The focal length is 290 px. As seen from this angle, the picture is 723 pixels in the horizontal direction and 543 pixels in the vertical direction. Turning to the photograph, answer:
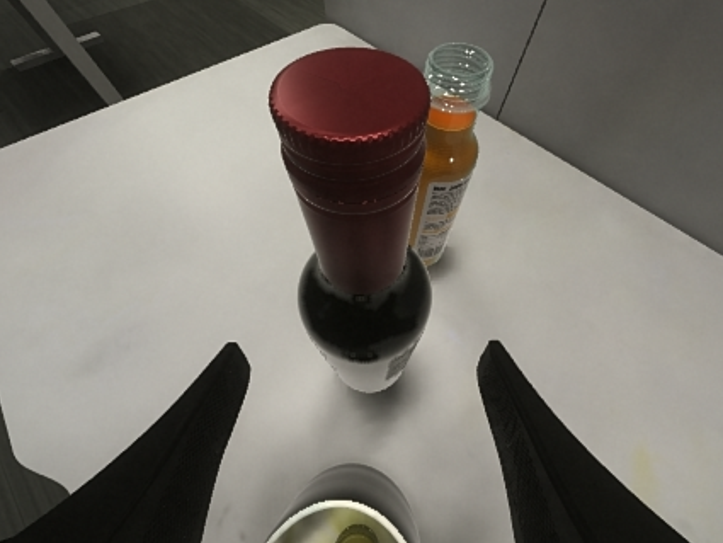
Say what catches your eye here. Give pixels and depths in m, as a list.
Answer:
- dark red wine bottle [359,320]: 0.106 m

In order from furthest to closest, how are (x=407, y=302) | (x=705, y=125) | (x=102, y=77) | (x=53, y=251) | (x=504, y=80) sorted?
1. (x=102, y=77)
2. (x=504, y=80)
3. (x=53, y=251)
4. (x=705, y=125)
5. (x=407, y=302)

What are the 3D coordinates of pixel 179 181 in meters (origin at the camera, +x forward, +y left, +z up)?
(0.372, 0.220, 0.112)

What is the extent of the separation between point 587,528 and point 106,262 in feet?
1.350

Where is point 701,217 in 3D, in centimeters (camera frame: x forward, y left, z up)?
(28.4, -36.6, 5.9)

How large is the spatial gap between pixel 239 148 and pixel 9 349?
11.72 inches

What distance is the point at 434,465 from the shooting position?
0.223 meters

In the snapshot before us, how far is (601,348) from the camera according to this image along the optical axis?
0.829 ft

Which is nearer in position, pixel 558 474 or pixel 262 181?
pixel 558 474

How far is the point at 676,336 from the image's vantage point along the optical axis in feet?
0.830

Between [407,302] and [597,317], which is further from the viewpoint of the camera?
[597,317]

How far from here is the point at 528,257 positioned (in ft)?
0.978

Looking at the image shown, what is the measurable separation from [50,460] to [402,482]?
267 mm

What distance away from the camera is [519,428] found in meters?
0.090

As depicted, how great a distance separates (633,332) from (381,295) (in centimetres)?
29.8

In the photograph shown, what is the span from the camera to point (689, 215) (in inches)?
11.48

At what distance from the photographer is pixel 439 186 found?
193 mm

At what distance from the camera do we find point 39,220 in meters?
0.353
